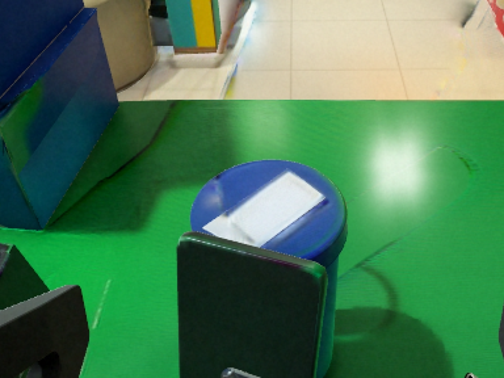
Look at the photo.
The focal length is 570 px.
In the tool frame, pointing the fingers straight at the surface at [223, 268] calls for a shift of 3.8 cm left and 8.2 cm down.
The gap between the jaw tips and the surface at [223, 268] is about 17.0 cm.
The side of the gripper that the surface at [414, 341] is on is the right.
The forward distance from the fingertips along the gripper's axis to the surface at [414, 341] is 24.2 cm.
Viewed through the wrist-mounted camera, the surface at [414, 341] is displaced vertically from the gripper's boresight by 20.8 cm down.
